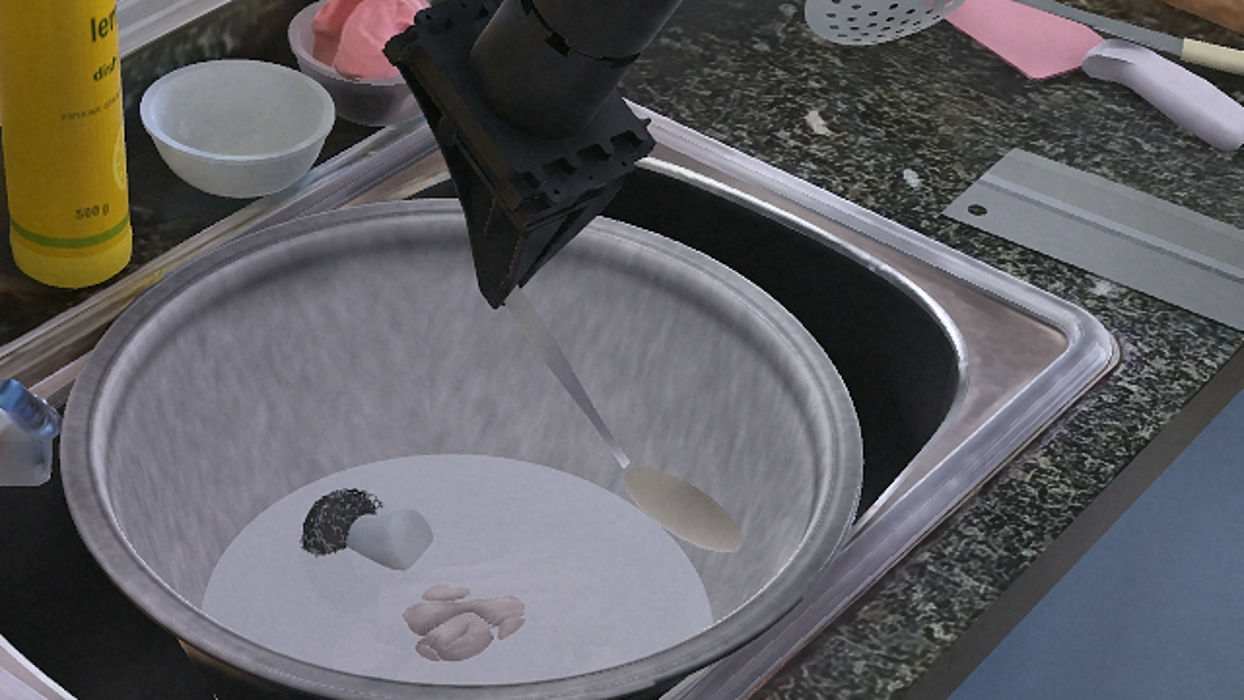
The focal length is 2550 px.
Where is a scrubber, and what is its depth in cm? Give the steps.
Pixel: (343, 514)
Edges: (305, 518), (433, 538)
Span in pixels = sqrt((433 - 305)^2 + (538 - 518)^2) = 130 px
Real span ≈ 6.2 cm
Depth = focal length * real span / span in pixels = 2550 * 6.2 / 130 = 121.6 cm
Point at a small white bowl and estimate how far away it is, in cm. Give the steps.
Pixel: (275, 107)
Edges: (146, 129), (332, 129)
Span in pixels = 332 - 146 = 186 px
Real span ≈ 9.1 cm
Depth = focal length * real span / span in pixels = 2550 * 9.1 / 186 = 124.8 cm
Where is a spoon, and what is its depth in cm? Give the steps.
Pixel: (704, 527)
Edges: (627, 472), (740, 547)
Span in pixels = sqrt((740 - 627)^2 + (547 - 472)^2) = 136 px
Real span ≈ 5.9 cm
Depth = focal length * real span / span in pixels = 2550 * 5.9 / 136 = 110.6 cm
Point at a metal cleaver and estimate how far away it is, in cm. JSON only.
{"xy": [1095, 232], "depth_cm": 131.1}
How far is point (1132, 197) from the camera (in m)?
1.342
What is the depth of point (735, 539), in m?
1.084
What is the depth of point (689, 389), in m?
1.241
